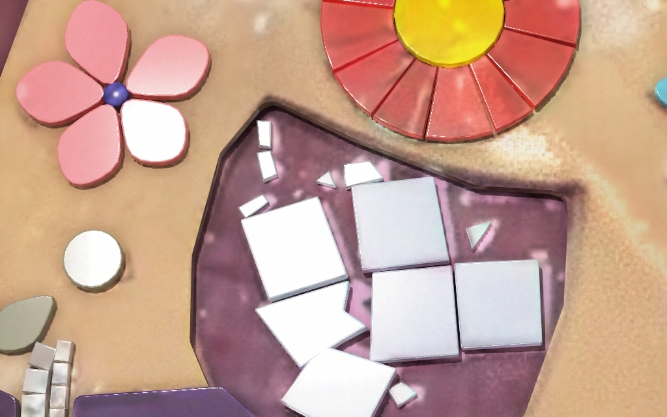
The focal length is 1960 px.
Input: How far does point (618, 409) sit from the white tile @ (334, 381) (cm)? Roughly is fine.
Output: 6
Input: Distance of the white tile @ (334, 381) from the lens (cm)? Roughly is fine.
Output: 44
Input: camera to point (203, 105) distance pls
Report lengths in cm. Roughly is fine.
Output: 46
Input: Based on this photo, what's the distance between point (183, 414) and point (175, 172) (cm)? Roughly is fine.
Output: 6
Input: So how far away from us is point (183, 414) in this picture (cm)? Roughly is fine.
Output: 43
